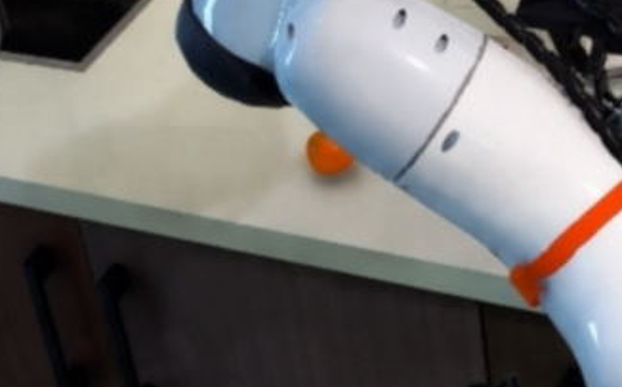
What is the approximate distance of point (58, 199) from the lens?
190.2cm

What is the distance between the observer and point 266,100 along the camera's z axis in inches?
45.55

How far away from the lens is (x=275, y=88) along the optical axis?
1.146 meters

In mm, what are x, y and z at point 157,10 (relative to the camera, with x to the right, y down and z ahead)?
(-190, -227, 2158)

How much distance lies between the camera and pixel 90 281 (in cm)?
198.5

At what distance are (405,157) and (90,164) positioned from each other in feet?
2.977

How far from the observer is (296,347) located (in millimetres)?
1897

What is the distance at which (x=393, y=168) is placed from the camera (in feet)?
3.512

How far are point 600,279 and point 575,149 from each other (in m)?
0.079

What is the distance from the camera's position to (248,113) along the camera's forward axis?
1952mm

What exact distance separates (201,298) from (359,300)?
203mm

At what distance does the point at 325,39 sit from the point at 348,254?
0.723 m

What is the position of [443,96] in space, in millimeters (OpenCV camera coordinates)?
(79, -58, 1043)

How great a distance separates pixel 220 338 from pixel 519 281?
2.957 feet

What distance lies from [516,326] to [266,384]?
35.1 centimetres

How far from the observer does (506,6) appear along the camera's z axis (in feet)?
6.711

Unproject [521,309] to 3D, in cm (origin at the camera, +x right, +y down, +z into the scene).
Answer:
(20.5, 11.3, 171.1)

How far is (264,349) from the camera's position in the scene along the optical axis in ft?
6.310
